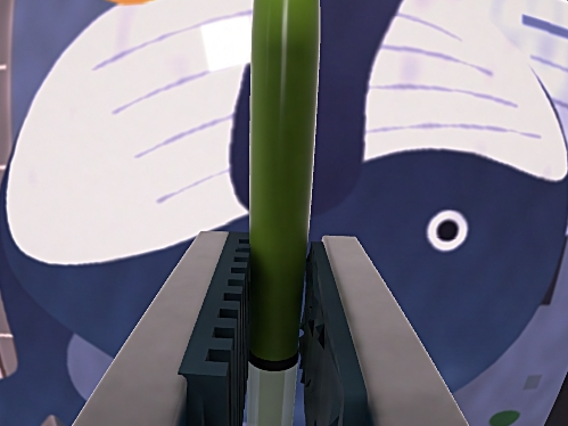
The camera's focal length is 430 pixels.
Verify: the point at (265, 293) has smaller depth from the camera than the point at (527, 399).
yep
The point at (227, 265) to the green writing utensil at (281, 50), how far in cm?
about 3.0 cm
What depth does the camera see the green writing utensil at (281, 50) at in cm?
about 5.6 cm
